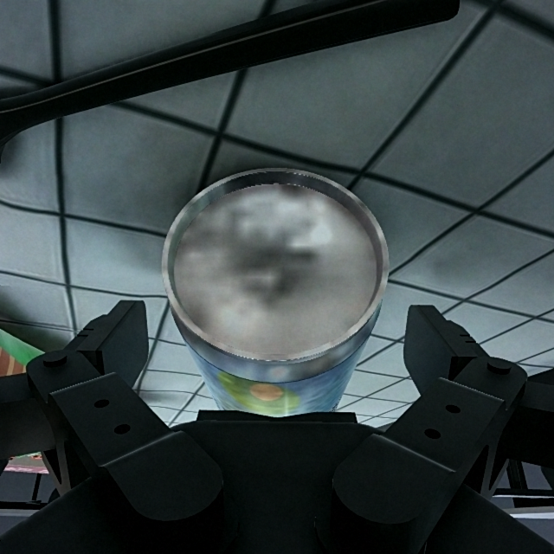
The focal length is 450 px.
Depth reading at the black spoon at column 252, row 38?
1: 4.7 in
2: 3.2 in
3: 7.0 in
2
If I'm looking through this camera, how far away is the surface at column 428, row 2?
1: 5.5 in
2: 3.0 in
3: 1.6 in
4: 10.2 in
2
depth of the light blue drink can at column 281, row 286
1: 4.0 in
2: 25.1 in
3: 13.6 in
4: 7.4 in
1
